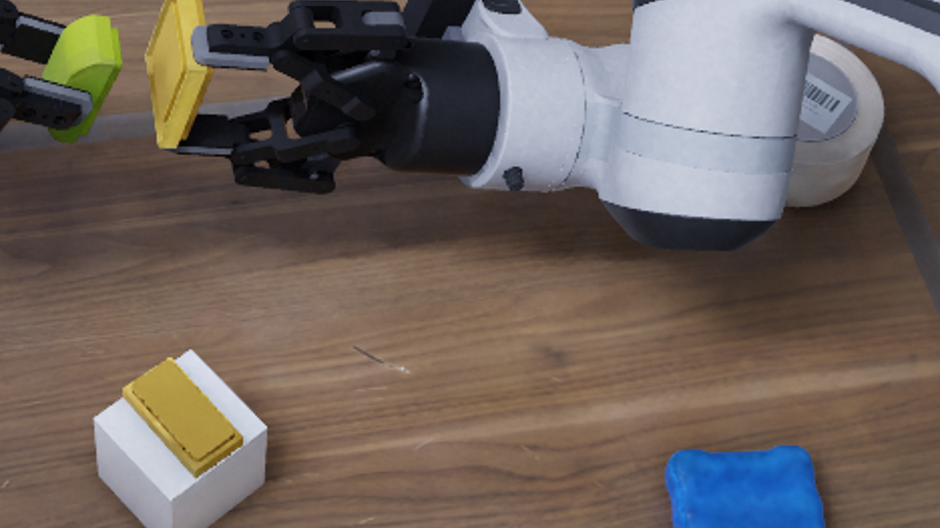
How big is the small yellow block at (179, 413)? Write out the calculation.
Actual span ~ 6.4 cm
Endpoints: (144, 373), (220, 459)
Apparent span = sqrt((220 - 144)**2 + (459 - 373)**2) = 115 px
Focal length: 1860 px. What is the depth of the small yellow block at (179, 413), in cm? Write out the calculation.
Depth = focal length * actual span / apparent span = 1860 * 6.4 / 115 = 103.5 cm
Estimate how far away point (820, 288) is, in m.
1.21
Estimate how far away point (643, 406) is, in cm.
112.9
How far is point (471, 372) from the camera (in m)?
1.13
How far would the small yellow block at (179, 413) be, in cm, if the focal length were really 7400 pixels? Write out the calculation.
Depth = focal length * actual span / apparent span = 7400 * 6.4 / 115 = 411.8 cm
